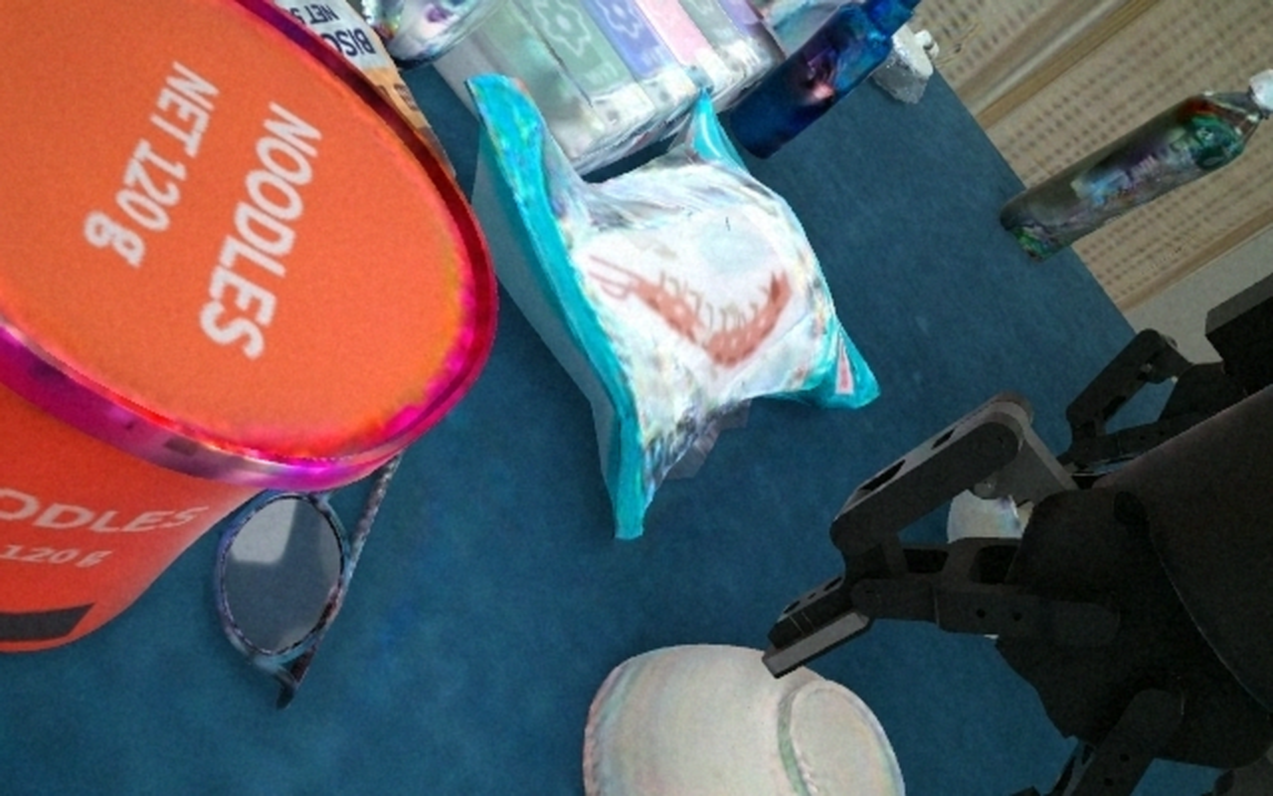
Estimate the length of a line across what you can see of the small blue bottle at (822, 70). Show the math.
Actual size: about 3.9 cm
Edge pixels: (799, 46), (847, 96)
Size in the image = sqrt((847 - 799)^2 + (96 - 46)^2) = 69 px
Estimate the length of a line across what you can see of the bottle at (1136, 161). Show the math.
Actual size: about 5.9 cm
Edge pixels: (1122, 135), (1155, 198)
Size in the image = sqrt((1155 - 1122)^2 + (198 - 135)^2) = 71 px
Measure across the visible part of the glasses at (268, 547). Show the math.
Actual size: about 3.8 cm
Edge pixels: (225, 529), (349, 581)
Size in the image = sqrt((349 - 225)^2 + (581 - 529)^2) = 134 px
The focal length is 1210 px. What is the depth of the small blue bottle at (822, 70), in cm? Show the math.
Depth = focal length * actual size / size in the image = 1210 * 3.9 / 69 = 68.4 cm
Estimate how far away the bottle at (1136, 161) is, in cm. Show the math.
Depth = focal length * actual size / size in the image = 1210 * 5.9 / 71 = 100.5 cm
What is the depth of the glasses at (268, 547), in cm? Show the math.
Depth = focal length * actual size / size in the image = 1210 * 3.8 / 134 = 34.3 cm
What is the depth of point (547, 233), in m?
0.426
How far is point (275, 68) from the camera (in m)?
0.254
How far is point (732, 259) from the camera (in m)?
0.503
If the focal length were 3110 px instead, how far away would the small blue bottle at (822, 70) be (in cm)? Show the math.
Depth = focal length * actual size / size in the image = 3110 * 3.9 / 69 = 175.8 cm
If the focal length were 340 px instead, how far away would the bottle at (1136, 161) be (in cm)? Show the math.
Depth = focal length * actual size / size in the image = 340 * 5.9 / 71 = 28.3 cm
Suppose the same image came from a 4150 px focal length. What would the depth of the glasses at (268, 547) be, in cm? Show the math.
Depth = focal length * actual size / size in the image = 4150 * 3.8 / 134 = 117.7 cm
